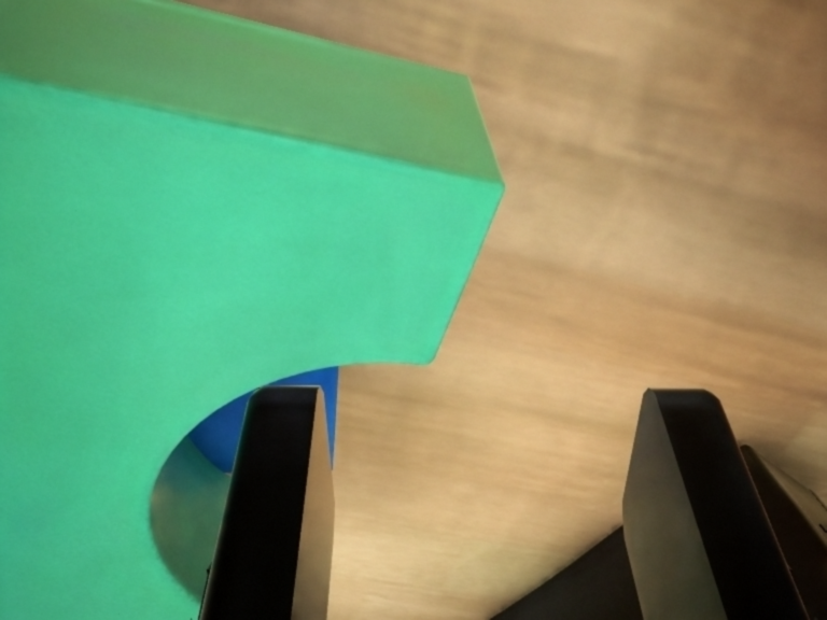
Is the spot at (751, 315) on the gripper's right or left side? right
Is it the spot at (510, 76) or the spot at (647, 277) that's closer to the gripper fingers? the spot at (510, 76)
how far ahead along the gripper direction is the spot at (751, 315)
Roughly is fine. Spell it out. five inches
